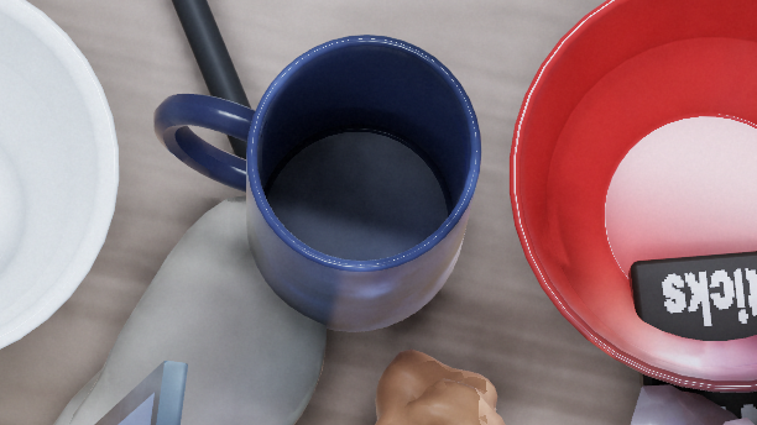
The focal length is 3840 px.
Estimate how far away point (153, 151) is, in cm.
138.4
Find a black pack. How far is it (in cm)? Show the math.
Position in the image: (679, 295)
Edge pixels: (691, 255), (698, 339)
Size in the image = sqrt((698 - 691)**2 + (339 - 255)**2) = 84 px
True size ~ 3.0 cm
Distance from the camera = focal length * true size / size in the image = 3840 * 3.0 / 84 = 137.1 cm
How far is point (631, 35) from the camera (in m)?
1.344
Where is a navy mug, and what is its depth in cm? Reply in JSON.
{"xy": [354, 229], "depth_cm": 136.7}
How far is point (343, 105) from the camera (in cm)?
134.5
